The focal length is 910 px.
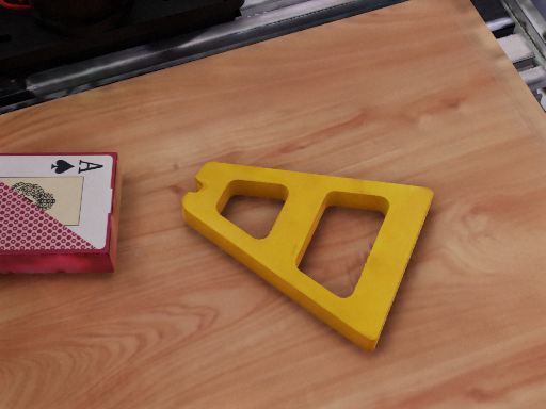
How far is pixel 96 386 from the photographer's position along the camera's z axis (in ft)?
1.488

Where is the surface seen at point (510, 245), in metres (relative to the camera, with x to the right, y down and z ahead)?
(0.131, 0.023, 0.500)

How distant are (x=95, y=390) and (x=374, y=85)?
0.248m

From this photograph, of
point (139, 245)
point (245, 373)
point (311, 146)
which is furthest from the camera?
point (311, 146)

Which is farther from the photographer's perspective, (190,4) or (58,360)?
(190,4)

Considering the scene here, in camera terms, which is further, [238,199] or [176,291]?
[238,199]

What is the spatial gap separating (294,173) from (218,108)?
75mm

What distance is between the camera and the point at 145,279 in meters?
0.485

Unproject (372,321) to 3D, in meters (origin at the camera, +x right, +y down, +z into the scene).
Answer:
(0.050, 0.059, 0.457)

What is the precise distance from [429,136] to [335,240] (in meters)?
0.092

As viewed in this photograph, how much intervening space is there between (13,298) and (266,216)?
14.3 cm

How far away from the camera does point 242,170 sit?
1.652 feet

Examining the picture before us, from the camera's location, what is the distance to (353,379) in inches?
18.01

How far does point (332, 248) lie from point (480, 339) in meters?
0.092

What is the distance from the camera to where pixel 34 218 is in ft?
1.569

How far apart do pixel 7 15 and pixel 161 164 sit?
0.138 meters

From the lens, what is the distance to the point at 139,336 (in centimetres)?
46.8

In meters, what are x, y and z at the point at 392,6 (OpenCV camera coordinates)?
(0.078, -0.129, 0.593)

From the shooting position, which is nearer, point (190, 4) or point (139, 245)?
point (139, 245)

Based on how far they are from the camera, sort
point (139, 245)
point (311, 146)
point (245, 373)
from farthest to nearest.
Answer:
point (311, 146)
point (139, 245)
point (245, 373)

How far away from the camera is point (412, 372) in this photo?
1.510ft

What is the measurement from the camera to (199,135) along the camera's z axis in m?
0.536

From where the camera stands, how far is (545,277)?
49.0cm
